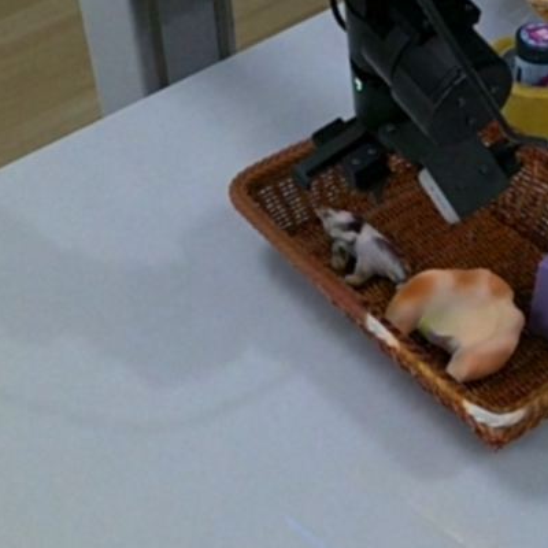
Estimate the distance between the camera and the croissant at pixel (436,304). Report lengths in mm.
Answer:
867 millimetres
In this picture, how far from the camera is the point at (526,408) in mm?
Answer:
753 millimetres
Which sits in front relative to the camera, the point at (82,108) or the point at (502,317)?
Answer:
the point at (502,317)
